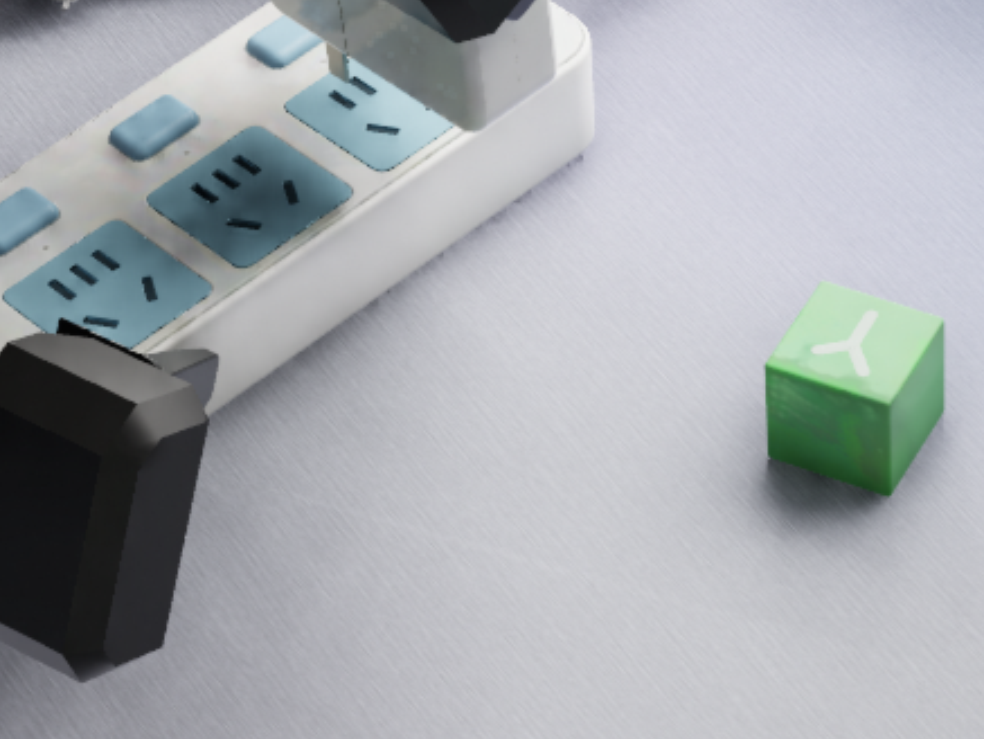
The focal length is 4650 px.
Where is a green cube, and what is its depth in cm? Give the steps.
Location: (832, 413)
Opposite edges: (825, 475), (883, 299)
Size in pixels = √((883 - 825)² + (475 - 299)²) = 185 px
Real size ≈ 4.0 cm
Depth = focal length · real size / size in pixels = 4650 · 4.0 / 185 = 100.5 cm
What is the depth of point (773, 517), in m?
0.995
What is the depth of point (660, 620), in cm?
97.7
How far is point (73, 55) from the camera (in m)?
1.134
